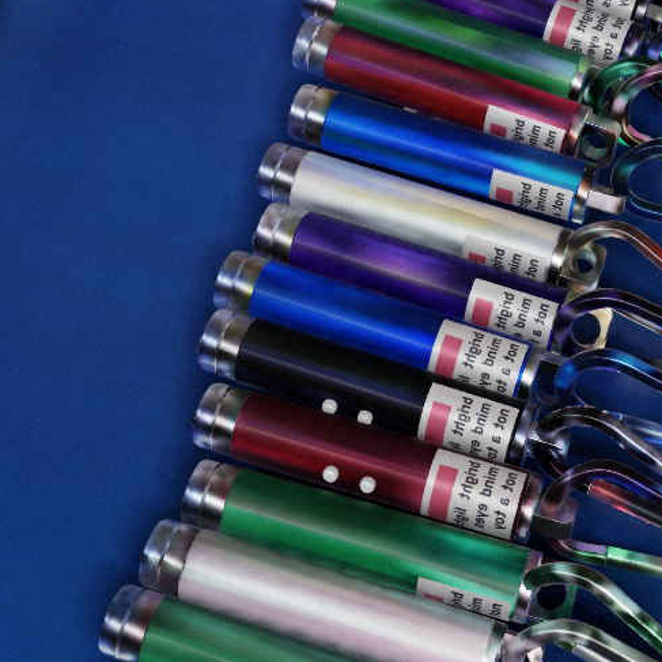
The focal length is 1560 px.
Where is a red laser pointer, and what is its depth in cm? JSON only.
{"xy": [377, 477], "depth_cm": 28.1}
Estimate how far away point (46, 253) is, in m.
0.315
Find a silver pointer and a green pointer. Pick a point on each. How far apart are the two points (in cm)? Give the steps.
Silver pointer: at (231, 590), depth: about 26.9 cm
Green pointer: at (426, 549), depth: about 27.3 cm
Gap in the image plane: about 3.4 cm
Depth gap = 27.3 - 26.9 = 0.4 cm
Distance = sqrt(gap in the image plane^2 + depth gap^2) = sqrt(3.4^2 + 0.4^2) = 3.4 cm
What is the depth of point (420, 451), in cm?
28.3
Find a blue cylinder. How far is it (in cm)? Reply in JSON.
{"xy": [424, 329], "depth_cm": 29.5}
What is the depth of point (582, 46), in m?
0.334
